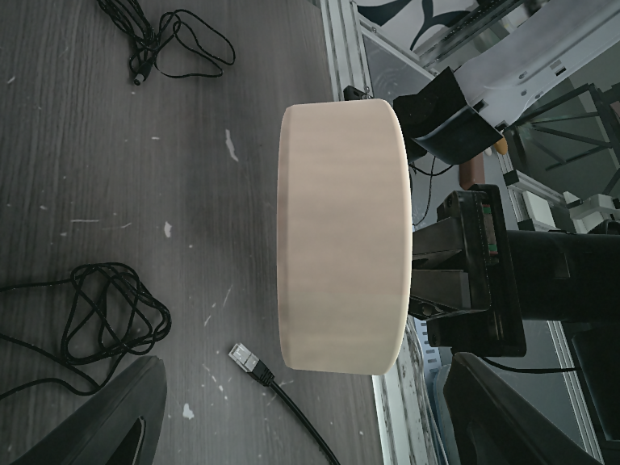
I need to point straight at the black network cable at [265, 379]. How much left/right, how much up/down?
Answer:
Roughly 3.5 centimeters left and 17.1 centimeters down.
Do we move right or left to line up with the beige clock?
Answer:
For the beige clock, it's right.
Relative to the gripper, how far over to the left or right is pixel [523, 340]?
Answer:
About 11.4 centimeters right.
What's the hand-relative offset to pixel [310, 285]?
Answer:
0.1 centimeters right, 1.2 centimeters up and 2.3 centimeters forward from the fingertips.
At what distance from the camera does the black network cable appear?
Answer:
I'd estimate 29.1 centimeters.
left/right distance from the fingertips to pixel [36, 349]
Answer:
From here, 16.0 centimeters left.
How far is the beige clock from the tool's pointing line, up or down, in the wrist camera image?
Answer:
I'd say 2.6 centimeters up.
